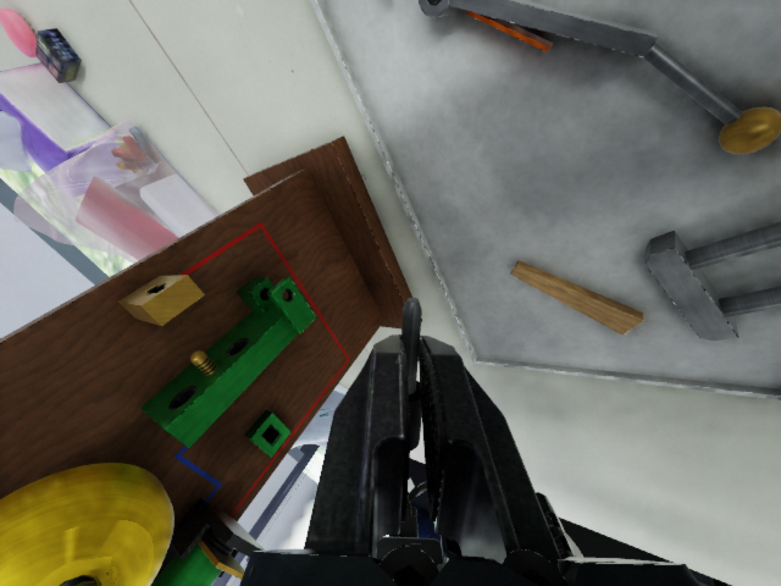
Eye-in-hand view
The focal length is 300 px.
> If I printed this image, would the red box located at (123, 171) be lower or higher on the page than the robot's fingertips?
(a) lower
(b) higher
b
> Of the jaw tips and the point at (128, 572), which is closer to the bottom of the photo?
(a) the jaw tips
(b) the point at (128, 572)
b
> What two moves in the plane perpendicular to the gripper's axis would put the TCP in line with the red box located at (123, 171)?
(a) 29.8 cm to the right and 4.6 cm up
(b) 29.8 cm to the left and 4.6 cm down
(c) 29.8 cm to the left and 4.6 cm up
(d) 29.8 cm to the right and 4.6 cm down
c
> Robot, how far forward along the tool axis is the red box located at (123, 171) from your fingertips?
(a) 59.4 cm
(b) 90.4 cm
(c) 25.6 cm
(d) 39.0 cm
c
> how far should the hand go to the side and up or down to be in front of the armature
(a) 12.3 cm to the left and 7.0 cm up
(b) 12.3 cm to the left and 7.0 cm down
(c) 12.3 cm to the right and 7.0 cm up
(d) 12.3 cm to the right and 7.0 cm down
c
